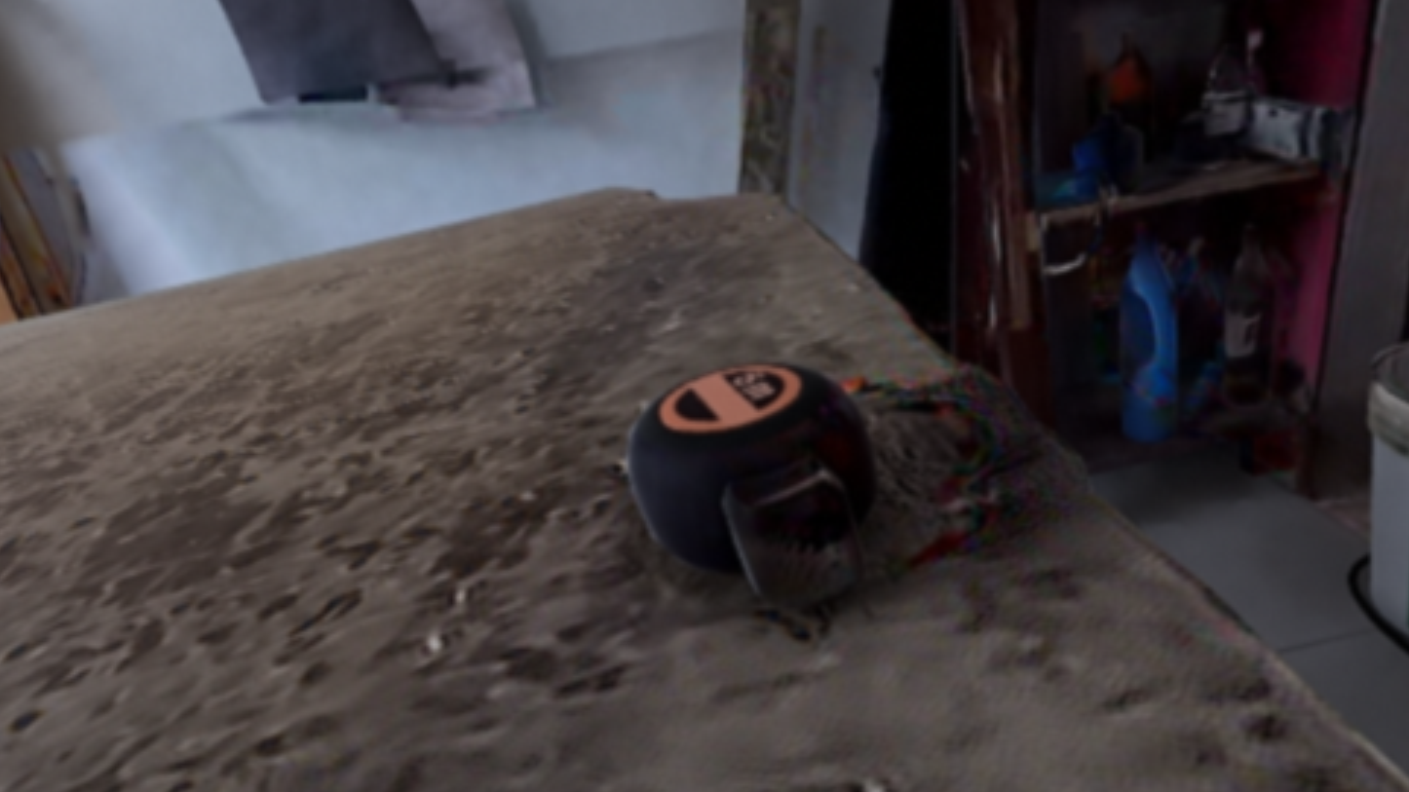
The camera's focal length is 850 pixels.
**How wide must the gripper open to fit around the black tape measure? Use inches. Tell me briefly.**
2.6 inches wide.

**Along the viewing direction, how far away is the black tape measure? Use inches. Tell me briefly.**
Close to 8.3 inches.

